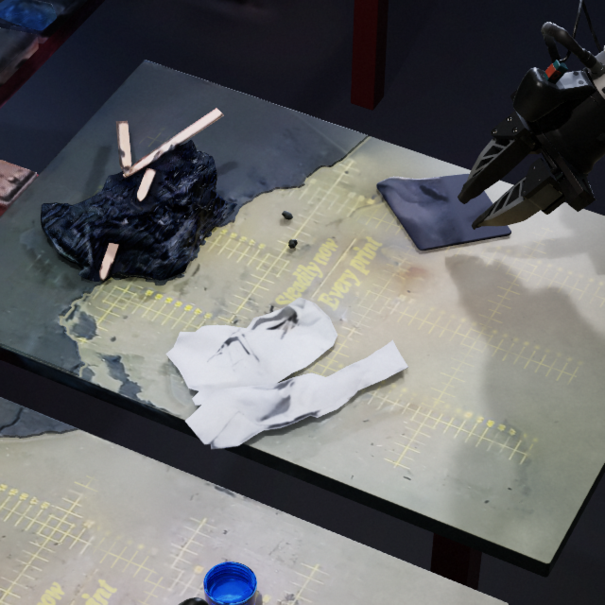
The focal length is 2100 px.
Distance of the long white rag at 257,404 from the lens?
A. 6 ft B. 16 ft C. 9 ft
A. 6 ft
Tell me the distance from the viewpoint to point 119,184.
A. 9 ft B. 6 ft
B. 6 ft
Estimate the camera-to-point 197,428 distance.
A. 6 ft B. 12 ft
A. 6 ft
